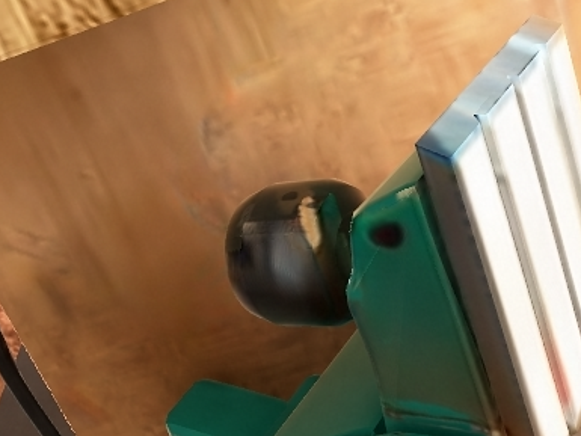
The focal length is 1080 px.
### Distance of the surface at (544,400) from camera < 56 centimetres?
yep

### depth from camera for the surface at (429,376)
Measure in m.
0.269 metres

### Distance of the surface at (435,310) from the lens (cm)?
25.7 centimetres

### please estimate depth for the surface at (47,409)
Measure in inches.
41.7 inches

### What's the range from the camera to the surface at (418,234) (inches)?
9.8 inches

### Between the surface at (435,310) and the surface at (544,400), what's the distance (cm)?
3.9 centimetres

